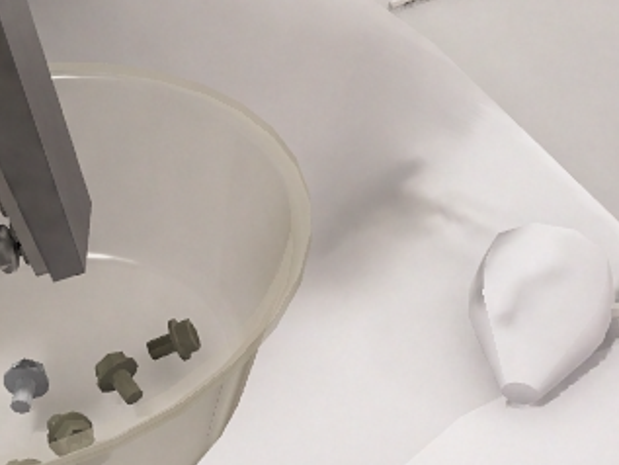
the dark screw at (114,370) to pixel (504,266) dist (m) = 0.07
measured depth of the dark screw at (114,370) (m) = 0.19
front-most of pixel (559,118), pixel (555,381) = pixel (555,381)
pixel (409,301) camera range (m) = 0.20
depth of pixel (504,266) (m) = 0.18
